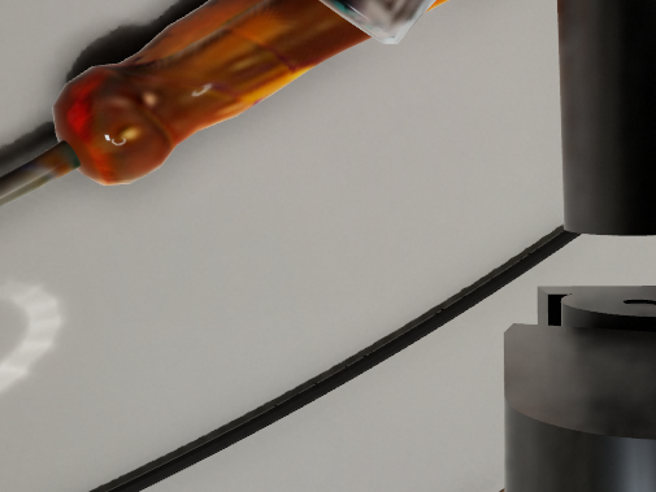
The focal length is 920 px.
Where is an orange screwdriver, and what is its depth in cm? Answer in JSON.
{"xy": [105, 120], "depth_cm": 14.7}
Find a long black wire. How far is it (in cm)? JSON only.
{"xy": [331, 382], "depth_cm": 19.2}
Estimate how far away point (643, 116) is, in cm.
8.0
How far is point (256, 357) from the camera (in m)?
0.187
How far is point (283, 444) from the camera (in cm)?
19.5
